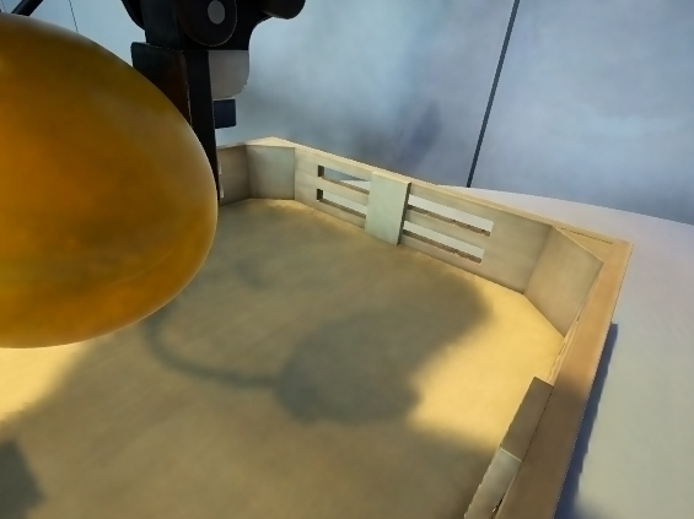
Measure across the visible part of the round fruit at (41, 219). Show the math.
Actual size ≈ 5.0 cm
Opposite edges: (41, 19), (41, 347)
Apparent size = 347 - 19 = 328 px
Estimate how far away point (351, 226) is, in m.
0.301
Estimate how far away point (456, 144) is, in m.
1.032
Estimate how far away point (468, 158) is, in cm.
102.6
